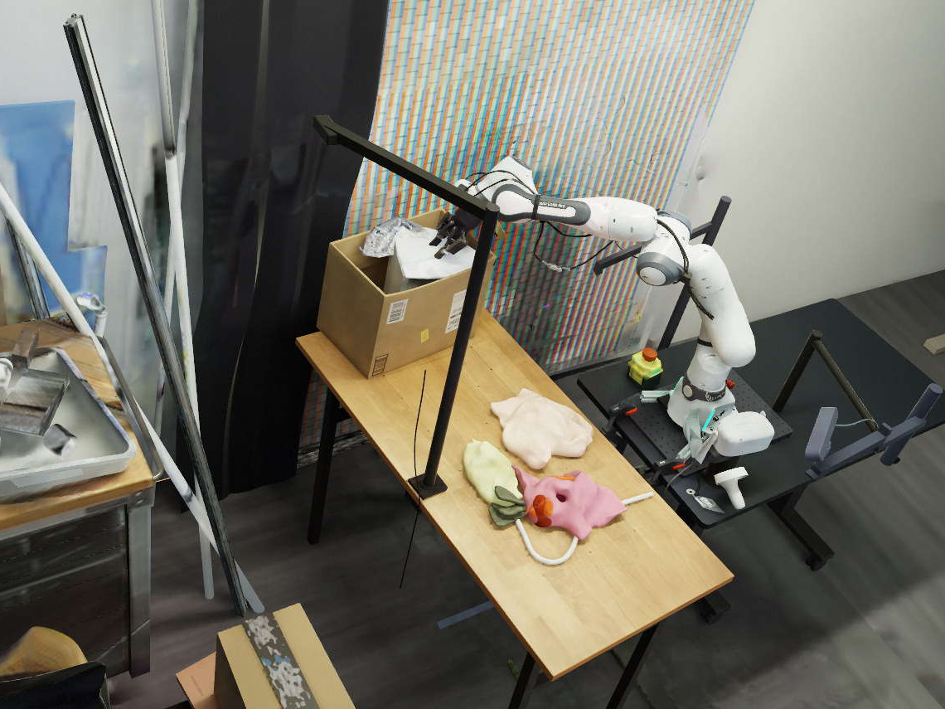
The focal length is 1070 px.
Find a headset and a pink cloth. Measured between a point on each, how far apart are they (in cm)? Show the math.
Headset: pixel (758, 436), depth ≈ 287.0 cm
Pink cloth: pixel (570, 508), depth ≈ 267.2 cm
Gap in the image plane ≈ 54.5 cm
Depth gap = 287.0 - 267.2 = 19.8 cm
Total distance = √(gap in the image plane² + depth gap²) = √(54.5² + 19.8²) = 58.0 cm
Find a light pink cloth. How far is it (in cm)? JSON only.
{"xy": [548, 425], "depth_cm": 287.9}
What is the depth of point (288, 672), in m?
2.336
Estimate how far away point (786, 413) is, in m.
3.301
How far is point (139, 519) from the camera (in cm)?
256.4
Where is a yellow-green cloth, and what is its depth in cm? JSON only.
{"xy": [495, 473], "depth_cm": 274.2}
